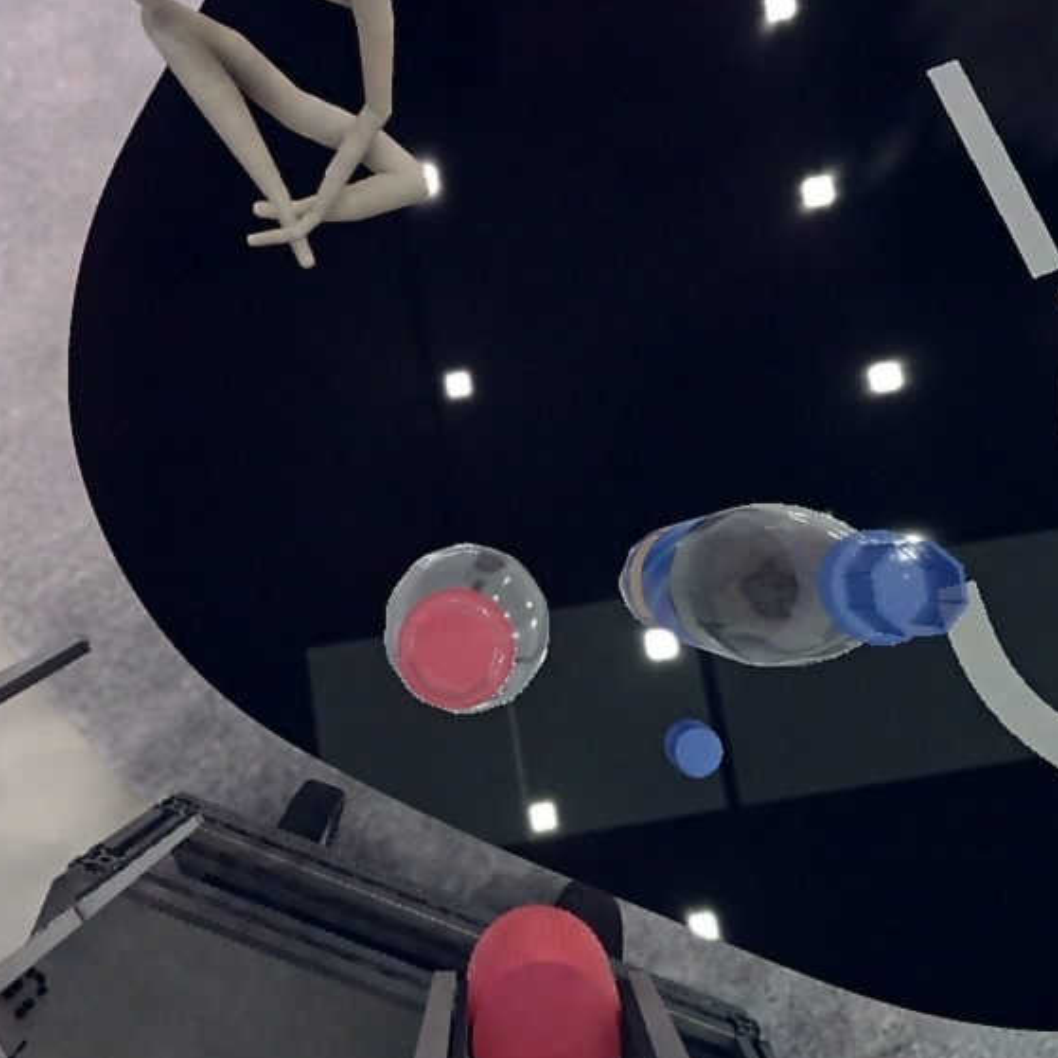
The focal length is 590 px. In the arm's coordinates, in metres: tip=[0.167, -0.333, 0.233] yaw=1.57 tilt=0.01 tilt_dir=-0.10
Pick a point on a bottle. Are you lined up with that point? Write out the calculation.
Bottle: pixel (491, 606)
Going straight down, the gripper lands at: (508, 716)
Error right in the picture ≈ -0.011 m
Error up in the picture ≈ 0.078 m
Picture right, in the arm's axes = (cos(yaw), sin(yaw)) = (cos(1.57), sin(1.57)) = (0.001, 1.000)
Picture up, in the arm's axes = (-sin(yaw), cos(yaw)) = (-1.000, 0.001)
Move = error right * picture right + error up * picture up = -0.011 * (0.001, 1.000) + 0.078 * (-1.000, 0.001) = (-0.078, -0.011) m
Target = tip + move = (0.167, -0.333) + (-0.078, -0.011) = (0.089, -0.344) m
Length of the move = sqrt((-0.078)^2 + (-0.011)^2) = 0.079 m
Lined up (within 0.02 m)? 0.079 >= 0.02, so no
